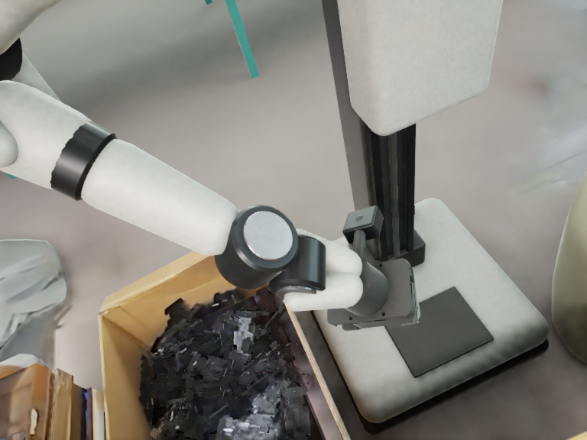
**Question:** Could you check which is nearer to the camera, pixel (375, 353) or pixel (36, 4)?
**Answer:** The closer one is pixel (36, 4).

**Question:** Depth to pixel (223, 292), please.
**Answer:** I'd estimate 115.3 cm.

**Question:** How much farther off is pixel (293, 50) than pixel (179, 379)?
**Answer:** Something like 119.6 cm.

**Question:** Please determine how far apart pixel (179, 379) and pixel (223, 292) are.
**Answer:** The distance is about 25.1 cm.

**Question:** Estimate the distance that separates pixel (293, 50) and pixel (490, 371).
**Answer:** I'd say 181.5 cm.

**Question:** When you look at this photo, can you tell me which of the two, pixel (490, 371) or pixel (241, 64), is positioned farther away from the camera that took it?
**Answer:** Pixel (241, 64), it's more distant.

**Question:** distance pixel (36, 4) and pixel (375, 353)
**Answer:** ~89.6 cm

